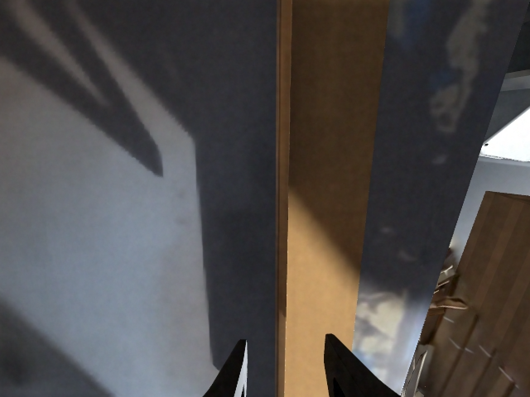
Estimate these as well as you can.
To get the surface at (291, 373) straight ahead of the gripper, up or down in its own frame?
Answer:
Move down.
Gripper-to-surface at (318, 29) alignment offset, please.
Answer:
Slide 0.015 m right and 0.127 m up.
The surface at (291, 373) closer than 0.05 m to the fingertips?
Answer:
no
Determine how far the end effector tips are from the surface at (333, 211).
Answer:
My estimate: 0.068 m.
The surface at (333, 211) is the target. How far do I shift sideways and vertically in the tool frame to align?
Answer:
The gripper should go 0.027 m right and 0.044 m up.
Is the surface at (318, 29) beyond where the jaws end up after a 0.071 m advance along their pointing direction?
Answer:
no
